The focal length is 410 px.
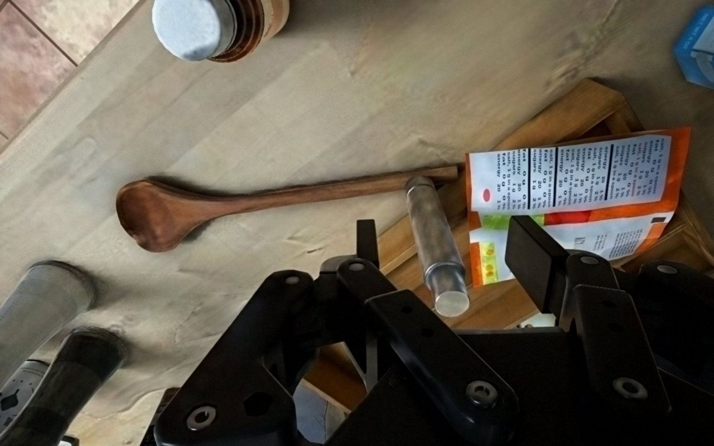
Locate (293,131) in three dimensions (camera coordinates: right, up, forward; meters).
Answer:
(-0.052, 0.074, 0.335)

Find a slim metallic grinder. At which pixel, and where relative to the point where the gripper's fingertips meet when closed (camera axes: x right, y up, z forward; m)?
(439, 261), offset (0.014, -0.017, 0.068)

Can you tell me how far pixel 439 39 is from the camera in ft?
0.984

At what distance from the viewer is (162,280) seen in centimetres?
41.3

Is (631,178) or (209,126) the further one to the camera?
(209,126)

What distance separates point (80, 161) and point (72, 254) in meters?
0.103

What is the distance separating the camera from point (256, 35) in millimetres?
200

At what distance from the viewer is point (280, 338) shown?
0.328ft

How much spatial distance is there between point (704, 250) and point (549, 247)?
0.297 meters

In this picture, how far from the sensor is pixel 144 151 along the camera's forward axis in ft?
1.129

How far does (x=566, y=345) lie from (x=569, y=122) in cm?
24.0

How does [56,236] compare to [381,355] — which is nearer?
[381,355]

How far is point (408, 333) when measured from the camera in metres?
0.086

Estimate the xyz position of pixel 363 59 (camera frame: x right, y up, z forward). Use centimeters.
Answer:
(0.5, 12.2, 30.7)

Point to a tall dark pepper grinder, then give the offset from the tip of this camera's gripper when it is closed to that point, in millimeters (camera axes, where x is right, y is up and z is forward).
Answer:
[91, 367], offset (-303, -141, 248)

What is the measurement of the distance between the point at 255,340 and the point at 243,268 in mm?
326

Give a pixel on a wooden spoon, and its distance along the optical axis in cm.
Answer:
(165, 205), 36.3 cm

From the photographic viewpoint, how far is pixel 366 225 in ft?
0.511

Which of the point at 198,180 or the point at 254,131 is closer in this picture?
the point at 254,131

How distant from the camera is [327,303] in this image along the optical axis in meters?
0.116

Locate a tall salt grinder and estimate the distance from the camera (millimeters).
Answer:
[22,329], 346 millimeters
